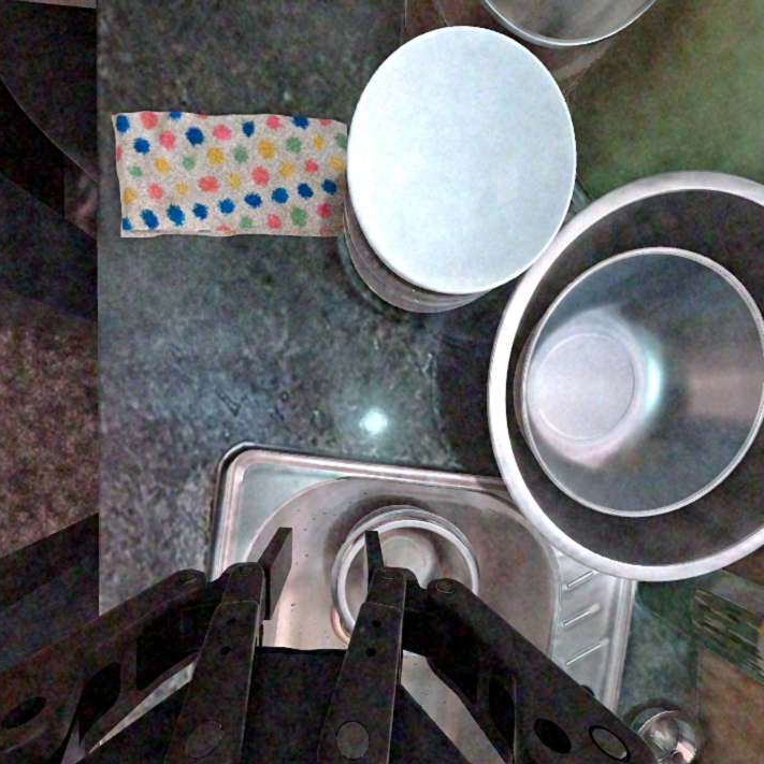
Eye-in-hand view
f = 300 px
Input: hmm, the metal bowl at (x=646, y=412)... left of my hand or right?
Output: right
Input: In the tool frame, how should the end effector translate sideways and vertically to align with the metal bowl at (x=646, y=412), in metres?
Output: 0.294 metres right; 0.064 metres up
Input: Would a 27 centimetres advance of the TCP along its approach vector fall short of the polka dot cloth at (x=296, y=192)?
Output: no
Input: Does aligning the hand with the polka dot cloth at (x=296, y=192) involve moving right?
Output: no
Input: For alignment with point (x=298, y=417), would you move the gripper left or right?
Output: left
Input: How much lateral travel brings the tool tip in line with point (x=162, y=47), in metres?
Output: 0.154 metres left
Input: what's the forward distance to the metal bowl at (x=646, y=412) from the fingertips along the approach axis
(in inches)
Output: roughly 5.5 inches
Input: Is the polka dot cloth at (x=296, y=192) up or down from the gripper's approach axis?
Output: up
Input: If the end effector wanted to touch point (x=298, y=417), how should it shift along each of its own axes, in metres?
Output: 0.040 metres left; 0.059 metres up; 0.125 metres forward
